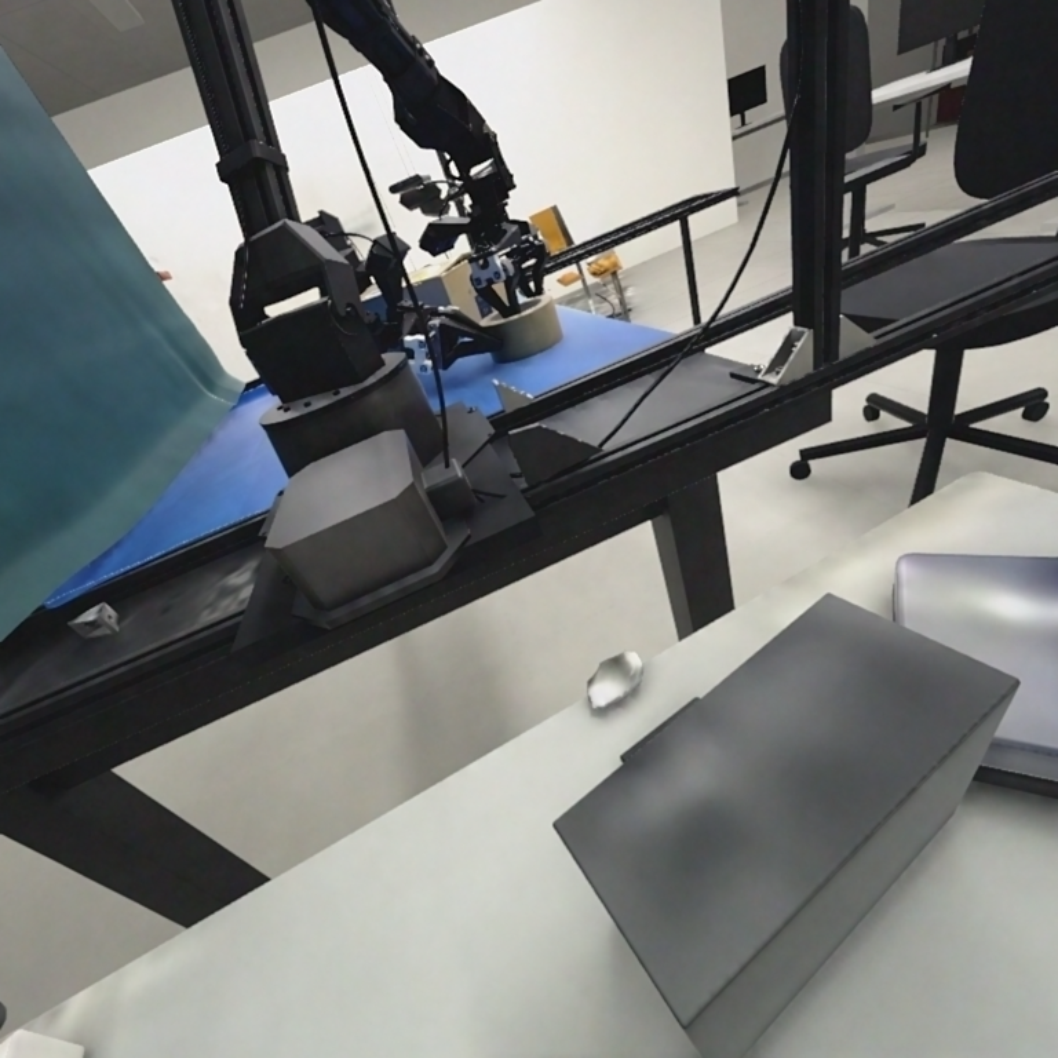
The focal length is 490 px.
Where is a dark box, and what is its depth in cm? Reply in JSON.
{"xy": [722, 863], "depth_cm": 10.2}
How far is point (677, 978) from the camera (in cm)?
9.0
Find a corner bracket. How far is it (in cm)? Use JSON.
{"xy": [105, 616], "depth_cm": 40.5}
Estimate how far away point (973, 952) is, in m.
0.131
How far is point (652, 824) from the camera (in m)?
0.112
